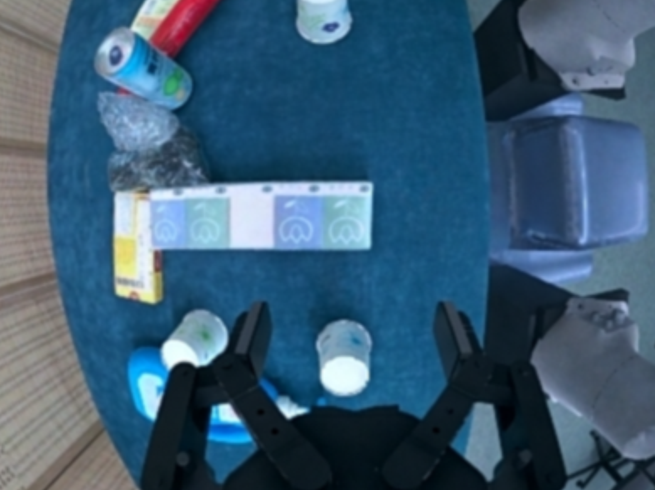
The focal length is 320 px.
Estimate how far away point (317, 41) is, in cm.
35.2
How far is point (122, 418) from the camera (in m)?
0.425
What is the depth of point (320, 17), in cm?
30.0
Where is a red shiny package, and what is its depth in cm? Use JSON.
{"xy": [169, 31], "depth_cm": 30.7}
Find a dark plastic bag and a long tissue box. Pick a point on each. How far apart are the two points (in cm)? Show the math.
Dark plastic bag: pixel (138, 165), depth ~ 32.2 cm
Long tissue box: pixel (263, 209), depth ~ 33.7 cm
Gap across the image ~ 17.3 cm
Depth gap = 33.7 - 32.2 = 1.5 cm
Straight-line distance = sqrt(gap across the image**2 + depth gap**2) = sqrt(17.3**2 + 1.5**2) = 17.4 cm
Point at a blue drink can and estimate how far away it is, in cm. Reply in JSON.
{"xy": [123, 58], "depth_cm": 22.0}
